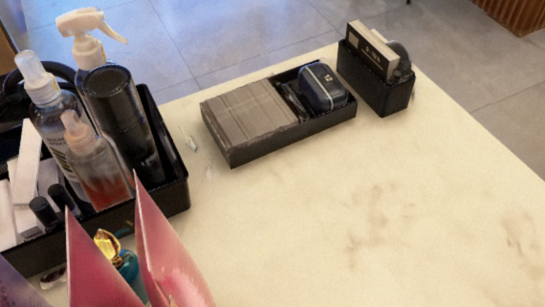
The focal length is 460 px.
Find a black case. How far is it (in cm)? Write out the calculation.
Location: (321, 99)
Edges: (303, 99), (337, 77)
Size in pixels = √((337 - 303)² + (99 - 77)²) = 40 px
True size ≈ 5.1 cm
Distance from the camera = focal length · true size / size in pixels = 460 · 5.1 / 40 = 58.6 cm
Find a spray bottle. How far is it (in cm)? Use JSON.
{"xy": [97, 164], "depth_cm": 41.3}
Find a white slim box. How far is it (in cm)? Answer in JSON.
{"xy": [31, 155], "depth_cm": 50.0}
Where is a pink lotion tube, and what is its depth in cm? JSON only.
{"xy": [95, 305], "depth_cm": 26.5}
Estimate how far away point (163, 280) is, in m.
0.276
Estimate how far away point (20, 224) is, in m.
0.471
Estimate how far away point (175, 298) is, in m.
0.300
